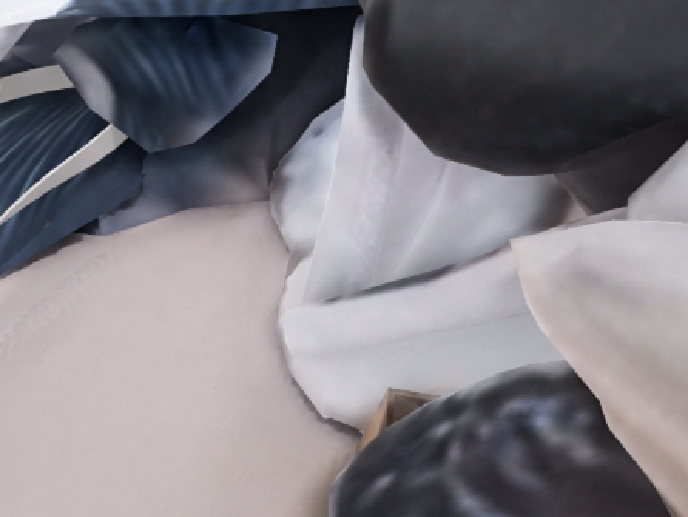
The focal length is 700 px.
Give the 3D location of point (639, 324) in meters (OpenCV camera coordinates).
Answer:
(0.054, 0.012, 0.131)

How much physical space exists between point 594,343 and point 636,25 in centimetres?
7.3

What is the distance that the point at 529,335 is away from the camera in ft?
0.863

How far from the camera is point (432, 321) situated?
28.2cm

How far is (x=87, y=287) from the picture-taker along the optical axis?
37.0cm

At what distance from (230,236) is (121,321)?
84 millimetres

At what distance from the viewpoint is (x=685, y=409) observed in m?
0.125

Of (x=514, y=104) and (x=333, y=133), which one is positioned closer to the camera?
(x=514, y=104)

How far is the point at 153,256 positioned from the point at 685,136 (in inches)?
11.10

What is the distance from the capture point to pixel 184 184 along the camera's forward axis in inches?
16.48

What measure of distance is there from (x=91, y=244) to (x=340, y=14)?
0.660 feet

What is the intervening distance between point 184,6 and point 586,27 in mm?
254

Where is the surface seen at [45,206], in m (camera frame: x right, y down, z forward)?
(-0.178, -0.031, 0.409)

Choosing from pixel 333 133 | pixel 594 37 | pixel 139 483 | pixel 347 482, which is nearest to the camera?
pixel 594 37

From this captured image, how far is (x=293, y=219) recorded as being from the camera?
38.7 centimetres

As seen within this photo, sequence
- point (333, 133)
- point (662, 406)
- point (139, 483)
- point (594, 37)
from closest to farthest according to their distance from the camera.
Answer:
point (662, 406) → point (594, 37) → point (139, 483) → point (333, 133)

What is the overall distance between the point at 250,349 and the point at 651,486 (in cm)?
19.7

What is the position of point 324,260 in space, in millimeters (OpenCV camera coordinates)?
(-9, 1, 321)

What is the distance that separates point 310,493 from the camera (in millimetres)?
266

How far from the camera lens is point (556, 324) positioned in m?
0.146

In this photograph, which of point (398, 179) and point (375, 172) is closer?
point (375, 172)

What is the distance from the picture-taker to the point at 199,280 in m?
0.371

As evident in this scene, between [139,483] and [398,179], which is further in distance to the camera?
[398,179]
